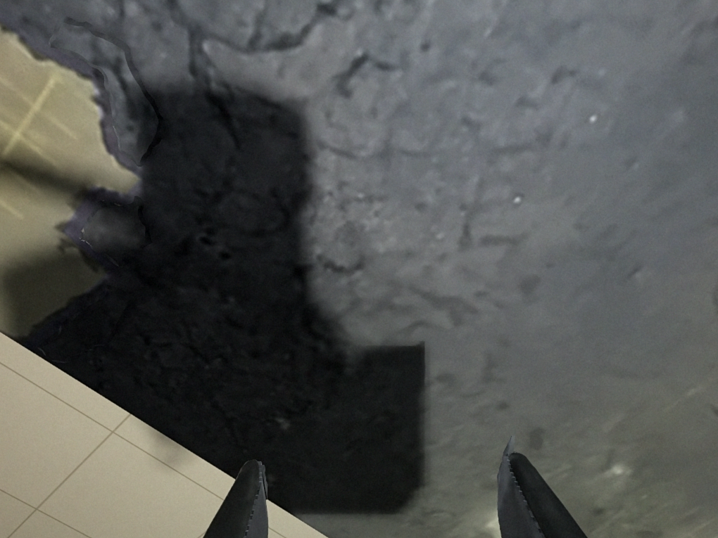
Q: Could you check which is nearer to the camera, the spot at 295,448 or the spot at 576,312?
A: The spot at 576,312
Q: Looking at this photo, what's the depth of the spot at 605,90? Say it as you would aloud.
A: Twelve centimetres
Q: how far is it the spot at 445,465 to the spot at 605,90
Say it as you would aloud.
A: Thirteen centimetres
